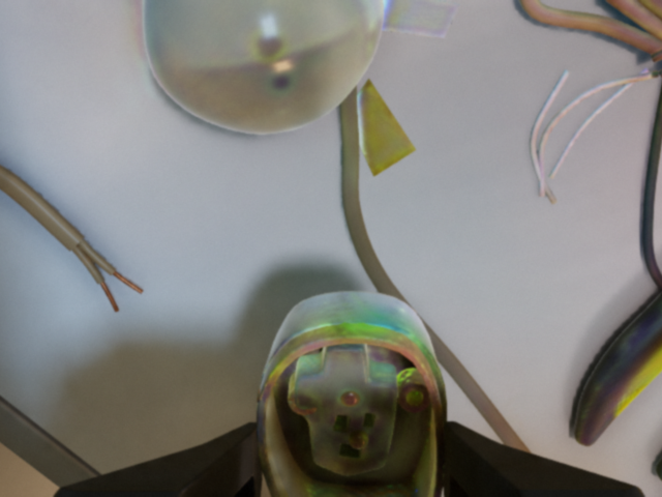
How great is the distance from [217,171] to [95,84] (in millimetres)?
43

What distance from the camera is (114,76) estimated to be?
0.249 m

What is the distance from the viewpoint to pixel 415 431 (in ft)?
0.689

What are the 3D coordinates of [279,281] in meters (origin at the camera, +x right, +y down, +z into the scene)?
(-0.016, 0.010, 0.268)

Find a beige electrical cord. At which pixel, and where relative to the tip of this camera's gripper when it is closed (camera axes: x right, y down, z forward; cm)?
[67, 229], offset (-8.5, -5.3, 6.0)

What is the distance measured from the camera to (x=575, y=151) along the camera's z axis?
0.828 feet

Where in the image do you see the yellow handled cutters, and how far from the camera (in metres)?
[632,360], 0.261 metres

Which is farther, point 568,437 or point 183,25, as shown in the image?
point 568,437

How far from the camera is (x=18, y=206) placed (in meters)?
0.262

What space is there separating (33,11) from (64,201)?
56 mm

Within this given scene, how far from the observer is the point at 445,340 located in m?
0.273

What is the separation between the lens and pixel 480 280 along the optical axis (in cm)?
26.6

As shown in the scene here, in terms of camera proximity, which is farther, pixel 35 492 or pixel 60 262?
pixel 35 492

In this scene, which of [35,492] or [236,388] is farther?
[35,492]

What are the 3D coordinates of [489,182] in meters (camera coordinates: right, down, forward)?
(0.049, -0.020, 0.256)

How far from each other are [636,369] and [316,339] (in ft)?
0.438

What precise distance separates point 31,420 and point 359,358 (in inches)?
5.79

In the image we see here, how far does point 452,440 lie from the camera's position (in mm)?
177

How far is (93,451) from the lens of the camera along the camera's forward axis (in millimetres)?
288
